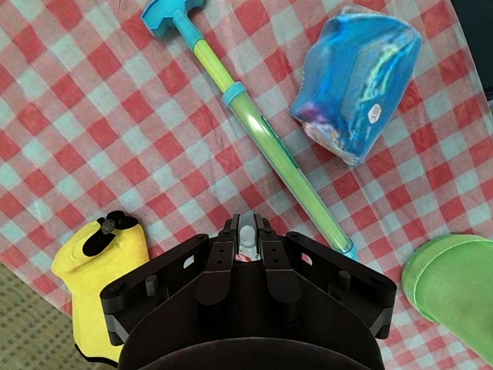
Operator: Width of the blue pack greater than 60 millimeters?
Robot: Yes
Operator: Measure the straight-line distance from the water pump @ (285,166) to the blue pack @ (377,65). Report lengths in millimeters.
Robot: 129 millimeters
Operator: Say the depth of the water pump. Report lengths in millimeters.
Robot: 184 millimeters
